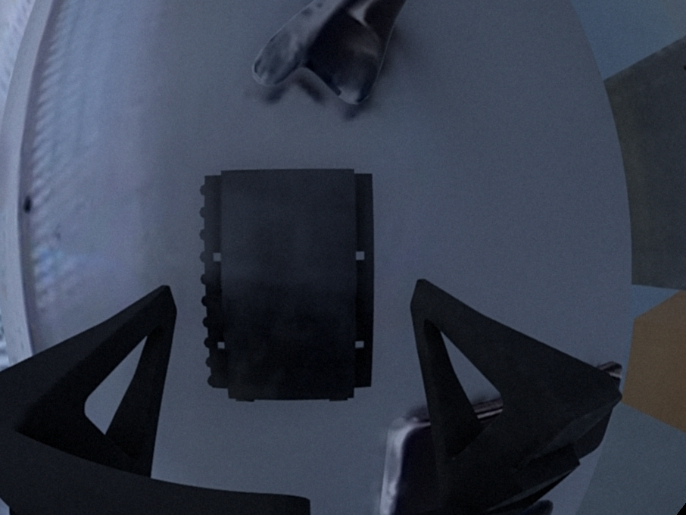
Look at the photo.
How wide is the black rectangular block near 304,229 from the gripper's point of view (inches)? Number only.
2.7
